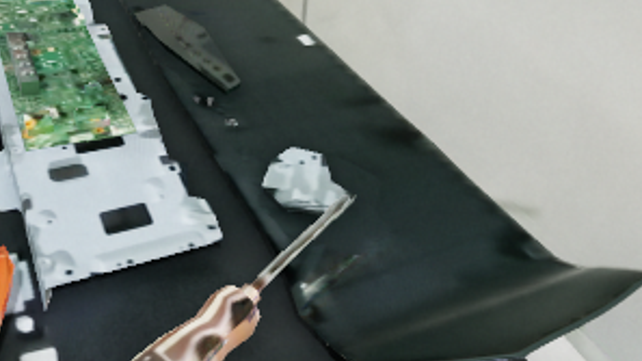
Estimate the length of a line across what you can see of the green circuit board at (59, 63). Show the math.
Actual size ≈ 7.8 cm
Endpoints: (6, 77), (99, 53)
Size in the image = √((99 − 6)² + (77 − 53)²) = 96 px
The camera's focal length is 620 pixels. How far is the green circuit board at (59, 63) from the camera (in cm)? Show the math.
Distance from the camera = focal length × actual size / size in the image = 620 × 7.8 / 96 = 50.4 cm
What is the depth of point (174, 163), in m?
0.433
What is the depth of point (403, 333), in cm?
33.3
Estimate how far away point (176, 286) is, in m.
0.364
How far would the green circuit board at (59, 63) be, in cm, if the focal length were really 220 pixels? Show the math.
Distance from the camera = focal length × actual size / size in the image = 220 × 7.8 / 96 = 17.9 cm
